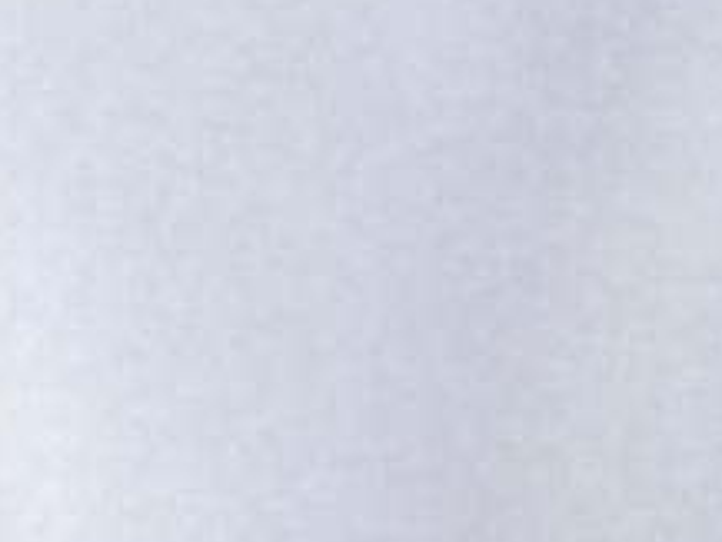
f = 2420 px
I need to know: is the point at (38, 257) over 3.2 cm from the camera? -> yes
Can you measure the point at (38, 257) to the point at (61, 443)? Reply in plain English. -> Estimated: 0.6 cm.
How much distance lies between the point at (377, 417) and the point at (567, 473), point to point? Reply in plain English. -> My estimate is 0.7 cm.
Depth of the point at (603, 397) from the viewer? Reply in plain English. -> Roughly 7.7 cm from the viewpoint.
Find the distance between the point at (51, 443) and the camera. Reply in plain English. -> 7.4 cm, roughly.
How far does the point at (61, 443) lie from the point of view of this shot? Reply in plain English. -> That's 7.4 cm.
